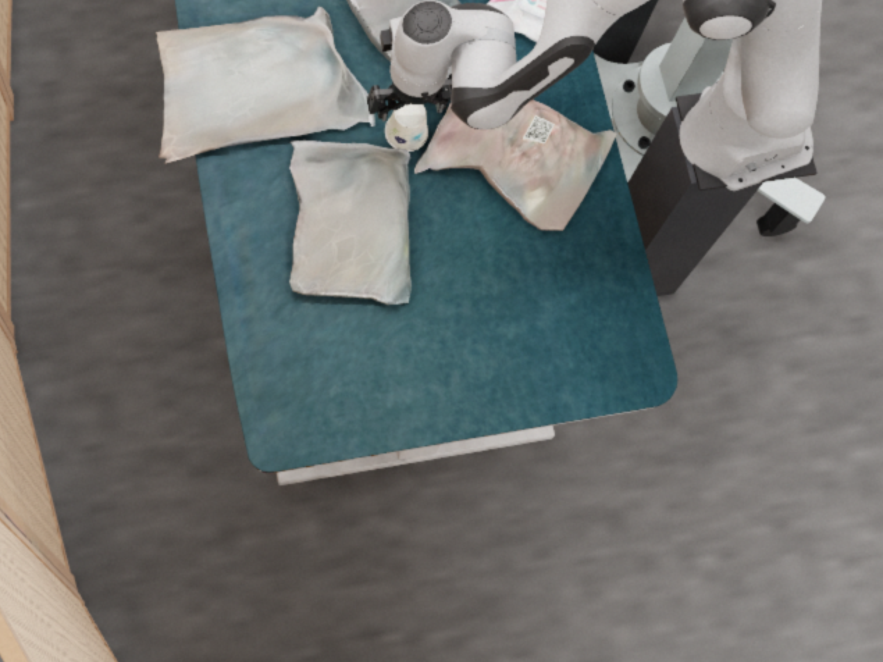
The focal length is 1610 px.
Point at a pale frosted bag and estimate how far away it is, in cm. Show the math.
Pixel: (237, 93)
Opposite edges: (164, 97), (344, 64)
Apparent size = √((344 − 164)² + (97 − 64)²) = 183 px
True size ≈ 30.7 cm
Depth = focal length × true size ÷ apparent size = 1610 × 30.7 ÷ 183 = 270.1 cm
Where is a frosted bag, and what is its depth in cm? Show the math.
Pixel: (529, 167)
Opposite edges: (441, 119), (589, 186)
Apparent size = √((589 − 441)² + (186 − 119)²) = 162 px
True size ≈ 26.9 cm
Depth = focal length × true size ÷ apparent size = 1610 × 26.9 ÷ 162 = 267.3 cm
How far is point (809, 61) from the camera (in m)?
2.305
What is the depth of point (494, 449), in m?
3.224
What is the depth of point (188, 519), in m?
3.150
